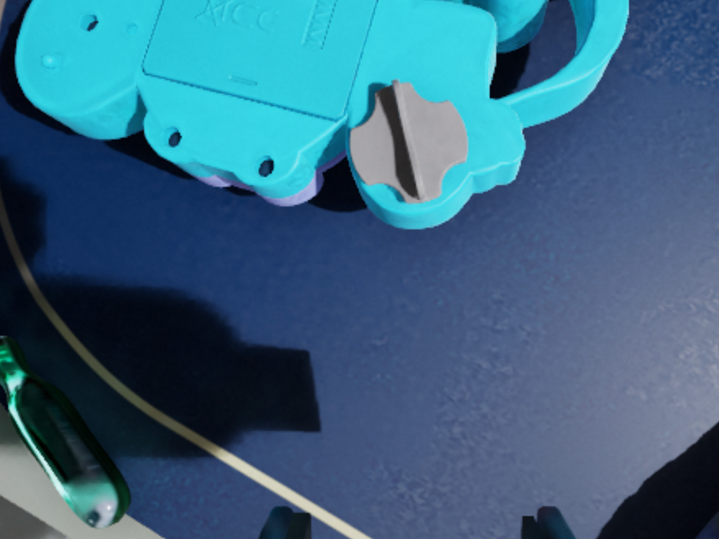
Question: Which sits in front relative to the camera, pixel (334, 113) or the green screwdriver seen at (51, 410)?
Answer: Pixel (334, 113)

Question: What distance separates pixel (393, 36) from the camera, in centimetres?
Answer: 13.3 centimetres

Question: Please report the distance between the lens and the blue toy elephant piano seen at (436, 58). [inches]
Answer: 5.2 inches

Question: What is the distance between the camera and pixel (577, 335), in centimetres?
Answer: 16.5 centimetres

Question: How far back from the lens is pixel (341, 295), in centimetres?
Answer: 17.6 centimetres

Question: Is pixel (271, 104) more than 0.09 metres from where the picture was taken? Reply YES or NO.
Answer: YES

